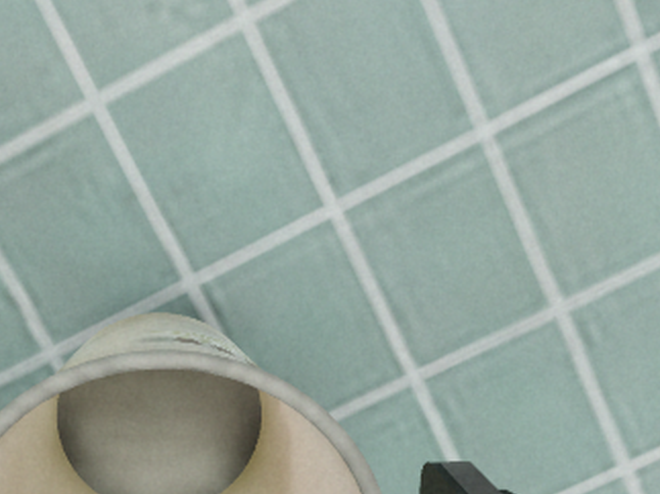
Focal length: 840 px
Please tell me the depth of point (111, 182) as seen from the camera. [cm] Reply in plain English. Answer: Looking through the camera, point (111, 182) is about 19.5 cm away.
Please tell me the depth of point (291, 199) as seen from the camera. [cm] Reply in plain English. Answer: Looking through the camera, point (291, 199) is about 20.5 cm away.
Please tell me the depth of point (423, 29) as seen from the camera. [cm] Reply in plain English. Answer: Looking through the camera, point (423, 29) is about 20.7 cm away.
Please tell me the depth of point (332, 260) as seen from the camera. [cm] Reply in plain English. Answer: Looking through the camera, point (332, 260) is about 20.8 cm away.
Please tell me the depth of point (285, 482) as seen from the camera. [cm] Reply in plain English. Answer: Looking through the camera, point (285, 482) is about 18.0 cm away.
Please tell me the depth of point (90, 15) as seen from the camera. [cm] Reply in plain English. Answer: Looking through the camera, point (90, 15) is about 19.0 cm away.
